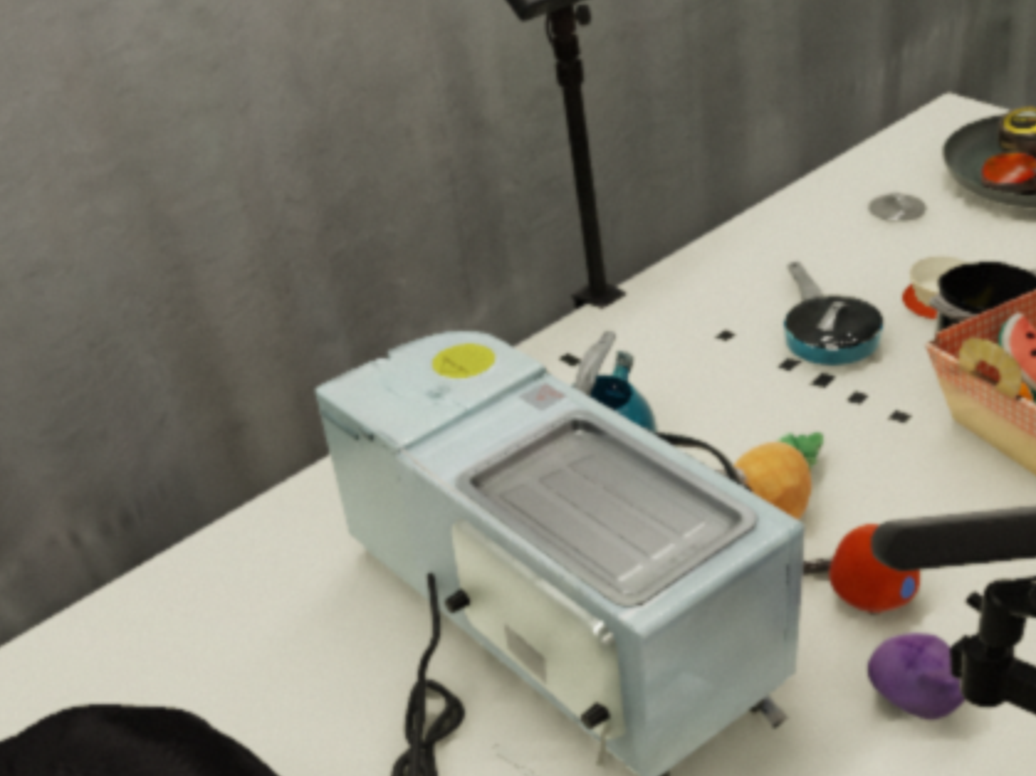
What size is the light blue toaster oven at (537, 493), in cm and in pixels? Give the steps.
True size ~ 48.0 cm
Edge pixels: (388, 354), (762, 703)
Apparent size = sqrt((762 - 388)**2 + (703 - 354)**2) = 512 px
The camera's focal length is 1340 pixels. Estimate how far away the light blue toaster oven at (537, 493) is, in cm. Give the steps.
Distance from the camera = focal length * true size / apparent size = 1340 * 48.0 / 512 = 125.6 cm
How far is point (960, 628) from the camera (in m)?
1.23
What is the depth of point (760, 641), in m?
1.10
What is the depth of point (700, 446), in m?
1.16
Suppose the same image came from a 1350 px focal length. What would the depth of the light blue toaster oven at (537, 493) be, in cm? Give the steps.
Distance from the camera = focal length * true size / apparent size = 1350 * 48.0 / 512 = 126.6 cm
